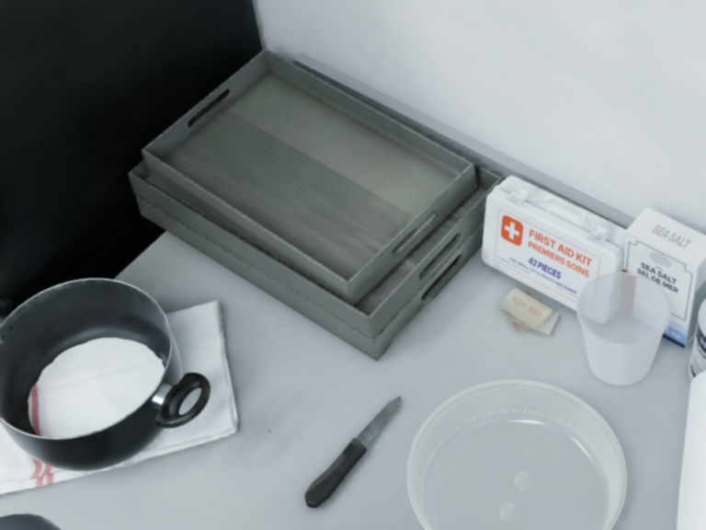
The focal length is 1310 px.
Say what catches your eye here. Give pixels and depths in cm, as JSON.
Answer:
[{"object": "kitchen knife", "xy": [355, 450], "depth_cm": 162.7}, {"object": "clear plastic cup", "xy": [617, 344], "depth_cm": 156.1}, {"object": "wooden tray", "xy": [298, 153], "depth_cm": 186.6}, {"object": "black pot", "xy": [35, 327], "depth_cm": 173.9}]

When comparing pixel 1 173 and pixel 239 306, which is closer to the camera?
pixel 1 173

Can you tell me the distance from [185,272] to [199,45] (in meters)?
0.328

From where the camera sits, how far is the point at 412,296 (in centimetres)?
172.1

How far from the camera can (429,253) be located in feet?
5.612

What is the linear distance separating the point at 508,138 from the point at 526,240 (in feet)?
0.491

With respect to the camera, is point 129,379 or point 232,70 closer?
point 129,379

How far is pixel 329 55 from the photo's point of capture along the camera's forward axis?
1.920 metres

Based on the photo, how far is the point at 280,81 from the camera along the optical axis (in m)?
1.963

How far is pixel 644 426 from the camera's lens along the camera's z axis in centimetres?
161.5

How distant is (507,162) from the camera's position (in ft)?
5.843

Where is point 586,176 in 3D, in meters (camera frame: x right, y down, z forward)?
(0.304, -0.116, 1.704)

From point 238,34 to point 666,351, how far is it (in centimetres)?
77.5

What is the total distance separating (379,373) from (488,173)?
316 millimetres

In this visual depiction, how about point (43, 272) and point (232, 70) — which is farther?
point (232, 70)

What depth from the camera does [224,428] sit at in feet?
5.462

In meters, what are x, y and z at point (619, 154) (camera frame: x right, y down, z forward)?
(0.332, -0.138, 1.629)

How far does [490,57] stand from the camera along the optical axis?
5.476 ft
